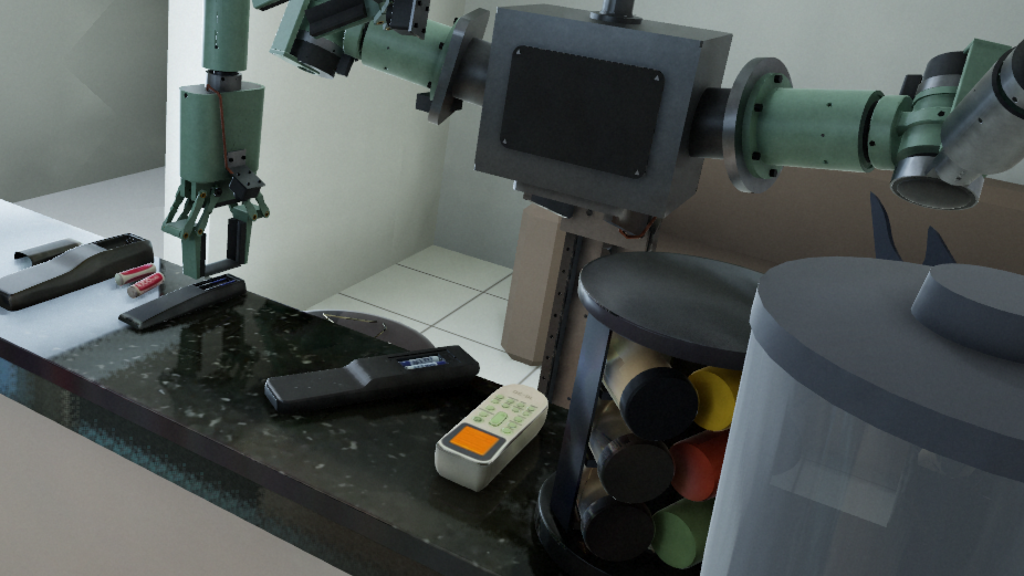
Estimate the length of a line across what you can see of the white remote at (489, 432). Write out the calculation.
Real size ~ 5.2 cm
Edges: (470, 413), (514, 457)
Size in the image = sqrt((514 - 470)**2 + (457 - 413)**2) = 62 px
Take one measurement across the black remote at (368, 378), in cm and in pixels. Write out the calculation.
Real size ~ 21.1 cm
Edges: (266, 395), (476, 361)
Size in the image = sqrt((476 - 266)**2 + (395 - 361)**2) = 213 px
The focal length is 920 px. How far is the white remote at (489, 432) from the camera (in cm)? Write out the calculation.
Depth = focal length * real size / size in the image = 920 * 5.2 / 62 = 77.2 cm
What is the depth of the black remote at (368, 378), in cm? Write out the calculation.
Depth = focal length * real size / size in the image = 920 * 21.1 / 213 = 91.1 cm
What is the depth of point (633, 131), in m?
1.154
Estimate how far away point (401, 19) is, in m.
0.662
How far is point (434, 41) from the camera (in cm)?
129.3
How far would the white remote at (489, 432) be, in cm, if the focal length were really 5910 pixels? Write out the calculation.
Depth = focal length * real size / size in the image = 5910 * 5.2 / 62 = 495.7 cm
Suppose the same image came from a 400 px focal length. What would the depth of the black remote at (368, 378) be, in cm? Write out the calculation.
Depth = focal length * real size / size in the image = 400 * 21.1 / 213 = 39.6 cm
